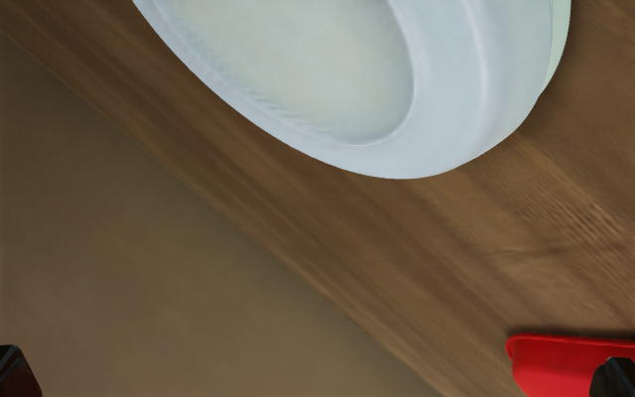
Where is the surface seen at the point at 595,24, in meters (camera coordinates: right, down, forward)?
(0.081, -0.050, 0.191)

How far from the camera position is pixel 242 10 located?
0.229 m

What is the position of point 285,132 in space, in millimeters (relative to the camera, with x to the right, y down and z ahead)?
(-14, -29, 285)

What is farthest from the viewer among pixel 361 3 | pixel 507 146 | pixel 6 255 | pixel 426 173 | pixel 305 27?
pixel 6 255

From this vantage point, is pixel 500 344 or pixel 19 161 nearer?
pixel 500 344

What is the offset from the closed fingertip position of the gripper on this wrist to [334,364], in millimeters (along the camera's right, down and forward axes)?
(17, 128, 508)

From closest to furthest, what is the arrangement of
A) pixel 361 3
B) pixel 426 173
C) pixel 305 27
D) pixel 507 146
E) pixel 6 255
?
pixel 361 3
pixel 305 27
pixel 426 173
pixel 507 146
pixel 6 255

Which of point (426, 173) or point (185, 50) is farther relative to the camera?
point (185, 50)

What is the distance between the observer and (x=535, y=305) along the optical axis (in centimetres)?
35.9

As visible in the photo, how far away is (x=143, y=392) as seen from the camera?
56.1 cm

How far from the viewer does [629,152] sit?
0.223 meters

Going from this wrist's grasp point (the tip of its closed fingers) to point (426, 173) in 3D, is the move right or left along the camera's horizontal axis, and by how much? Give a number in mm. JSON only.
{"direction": "right", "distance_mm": 41}

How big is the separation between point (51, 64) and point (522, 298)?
0.432 m

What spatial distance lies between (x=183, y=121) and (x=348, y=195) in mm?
149

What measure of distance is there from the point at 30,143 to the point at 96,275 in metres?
0.128

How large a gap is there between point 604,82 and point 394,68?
66 mm

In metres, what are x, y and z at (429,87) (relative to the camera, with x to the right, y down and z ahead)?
(0.034, -0.034, 0.200)

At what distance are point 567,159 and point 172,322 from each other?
0.418 m

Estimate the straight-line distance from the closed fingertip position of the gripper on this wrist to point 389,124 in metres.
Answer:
0.136

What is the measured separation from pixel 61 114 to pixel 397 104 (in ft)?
1.468

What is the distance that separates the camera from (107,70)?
19.25 inches

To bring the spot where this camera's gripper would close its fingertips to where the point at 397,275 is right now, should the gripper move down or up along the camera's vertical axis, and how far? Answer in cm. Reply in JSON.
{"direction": "down", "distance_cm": 2.5}

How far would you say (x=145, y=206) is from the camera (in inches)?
23.26

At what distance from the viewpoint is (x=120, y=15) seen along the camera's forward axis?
394 mm

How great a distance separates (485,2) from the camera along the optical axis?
6.54 inches

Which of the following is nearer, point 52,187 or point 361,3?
point 361,3

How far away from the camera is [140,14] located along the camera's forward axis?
37.6 centimetres
